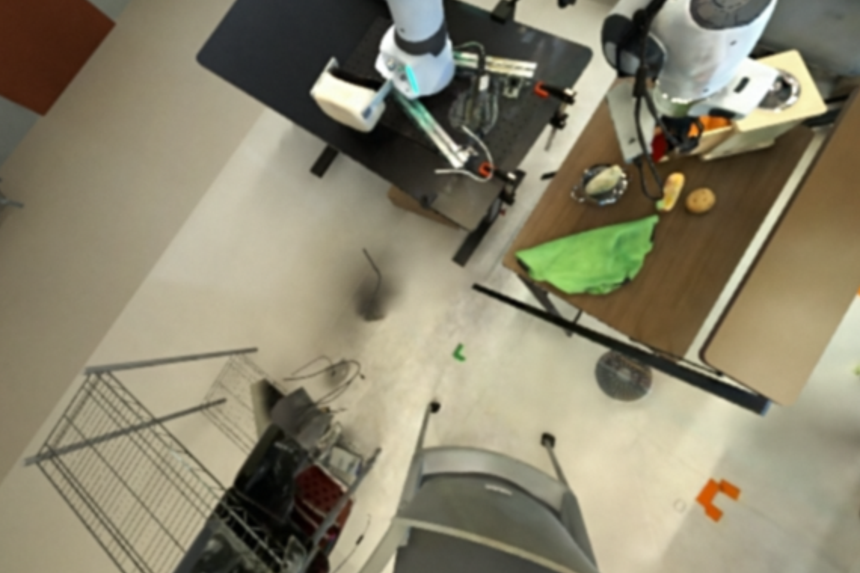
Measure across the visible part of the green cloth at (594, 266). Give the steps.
Real size ≈ 15.4 cm
Opposite edges: (585, 232), (601, 293)
Size in pixels = sqrt((601 - 585)^2 + (293 - 232)^2) = 63 px
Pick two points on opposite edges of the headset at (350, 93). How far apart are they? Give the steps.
Real size ≈ 18.6 cm
Opposite edges: (318, 80), (384, 108)
Size in pixels = sqrt((384 - 318)^2 + (108 - 80)^2) = 72 px
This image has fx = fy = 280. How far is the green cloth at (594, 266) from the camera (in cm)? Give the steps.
Depth = focal length * real size / size in pixels = 280 * 15.4 / 63 = 68.4 cm
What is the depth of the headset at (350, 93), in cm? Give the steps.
Depth = focal length * real size / size in pixels = 280 * 18.6 / 72 = 72.3 cm
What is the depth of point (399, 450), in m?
1.382
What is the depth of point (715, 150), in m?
0.657
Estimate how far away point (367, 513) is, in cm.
136.3
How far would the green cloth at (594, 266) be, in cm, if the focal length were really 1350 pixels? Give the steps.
Depth = focal length * real size / size in pixels = 1350 * 15.4 / 63 = 330.0 cm
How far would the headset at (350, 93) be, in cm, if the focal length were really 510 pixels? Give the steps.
Depth = focal length * real size / size in pixels = 510 * 18.6 / 72 = 131.8 cm
